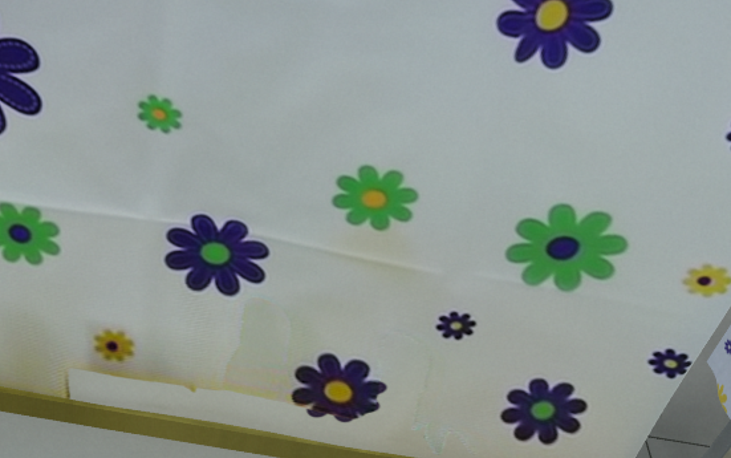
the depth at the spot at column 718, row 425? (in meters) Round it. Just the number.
1.8
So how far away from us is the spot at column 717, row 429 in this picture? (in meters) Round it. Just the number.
1.8
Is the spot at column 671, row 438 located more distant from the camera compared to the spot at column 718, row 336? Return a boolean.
false
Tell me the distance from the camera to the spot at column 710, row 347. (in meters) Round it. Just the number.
2.0
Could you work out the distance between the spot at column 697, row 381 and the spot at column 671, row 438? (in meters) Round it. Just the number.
0.2
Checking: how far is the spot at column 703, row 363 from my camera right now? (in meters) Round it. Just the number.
2.0
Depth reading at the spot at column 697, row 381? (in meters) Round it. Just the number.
1.9
